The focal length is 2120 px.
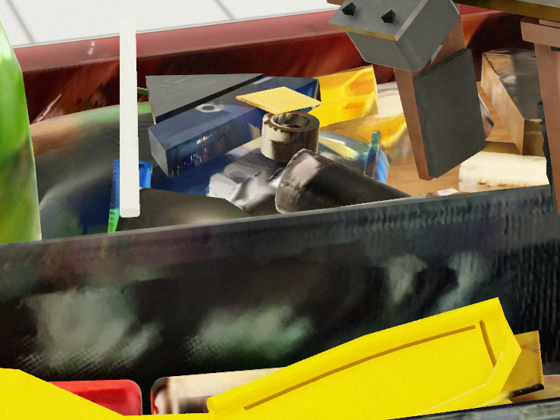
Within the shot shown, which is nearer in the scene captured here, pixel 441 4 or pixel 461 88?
pixel 441 4

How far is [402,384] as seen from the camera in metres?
0.68

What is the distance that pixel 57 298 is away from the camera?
701 millimetres

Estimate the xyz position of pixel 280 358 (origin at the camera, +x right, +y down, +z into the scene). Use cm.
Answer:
(0.0, 5.1, 72.9)

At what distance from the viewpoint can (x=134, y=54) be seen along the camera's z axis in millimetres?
978

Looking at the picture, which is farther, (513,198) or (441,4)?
(513,198)

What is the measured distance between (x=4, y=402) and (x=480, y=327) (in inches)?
6.28

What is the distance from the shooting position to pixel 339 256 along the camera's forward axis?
722 millimetres

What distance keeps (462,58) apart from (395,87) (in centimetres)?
33.1

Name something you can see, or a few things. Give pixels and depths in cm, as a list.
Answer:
- long white stick [126, 41]: 99.7 cm
- small yellow card [268, 103]: 89.7 cm

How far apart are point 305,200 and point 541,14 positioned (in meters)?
0.24

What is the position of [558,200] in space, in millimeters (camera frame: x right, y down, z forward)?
(85, -3, 645)

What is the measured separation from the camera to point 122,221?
31.99 inches

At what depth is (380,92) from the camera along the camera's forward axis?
1.00 metres

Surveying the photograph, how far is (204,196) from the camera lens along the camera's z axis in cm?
84.0

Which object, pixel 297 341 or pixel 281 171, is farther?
pixel 281 171

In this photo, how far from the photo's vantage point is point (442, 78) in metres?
0.68
